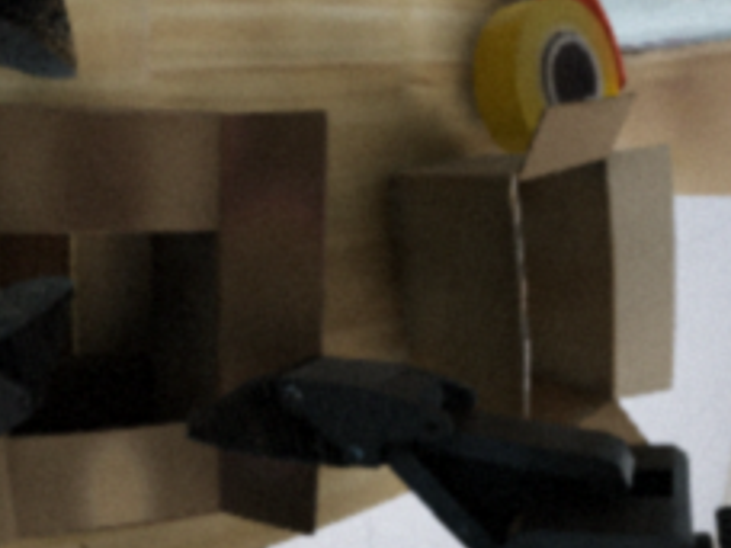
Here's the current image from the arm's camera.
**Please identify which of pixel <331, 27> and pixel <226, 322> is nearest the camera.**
pixel <226, 322>

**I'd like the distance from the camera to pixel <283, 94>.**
37.2 cm

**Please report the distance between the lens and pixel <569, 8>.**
44.1 cm

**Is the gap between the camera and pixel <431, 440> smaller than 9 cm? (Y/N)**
N

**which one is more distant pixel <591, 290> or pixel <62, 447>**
pixel <591, 290>

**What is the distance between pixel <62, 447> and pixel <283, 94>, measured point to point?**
24.8 cm

